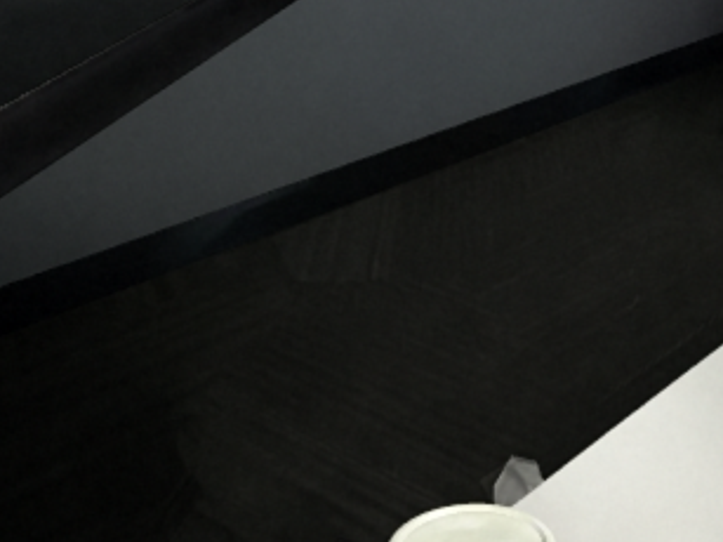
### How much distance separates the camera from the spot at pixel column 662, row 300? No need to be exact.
1.06 metres.

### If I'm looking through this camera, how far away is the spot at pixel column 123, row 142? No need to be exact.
1.16 metres.

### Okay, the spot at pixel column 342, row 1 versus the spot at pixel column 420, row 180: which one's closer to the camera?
The spot at pixel column 342, row 1.

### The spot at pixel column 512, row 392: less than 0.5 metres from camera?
Nope.

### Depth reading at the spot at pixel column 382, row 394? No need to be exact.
1.06 metres.

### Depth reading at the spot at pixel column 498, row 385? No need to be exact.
1.02 metres.

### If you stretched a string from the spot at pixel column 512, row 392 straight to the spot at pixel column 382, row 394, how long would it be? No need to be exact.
0.22 metres.

